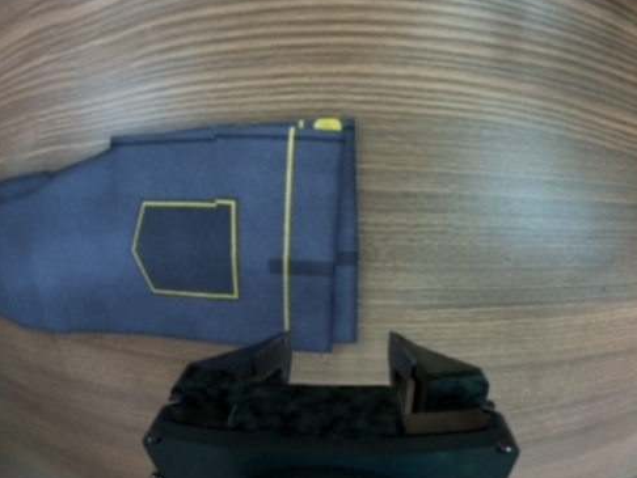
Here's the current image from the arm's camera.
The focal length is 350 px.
Straight-line distance, the spot at [392, 322] to the denim trousers at pixel [202, 261]: thirteen centimetres.
Measured from the camera, the denim trousers at pixel [202, 261] is twenty-two centimetres away.
The camera's distance to the spot at [60, 164] is greater than its distance to the spot at [615, 214] by three centimetres.
Seen from the camera, the spot at [392, 322] lies at a depth of twenty-three centimetres.
Of the spot at [370, 185] and the spot at [603, 406], the shallower in depth is the spot at [370, 185].
A straight line from the spot at [532, 194] to the spot at [60, 164] would be thirty-four centimetres long.
The depth of the spot at [619, 341] is twenty-two centimetres.
The estimated depth of the spot at [532, 194] from the camera is nineteen centimetres.
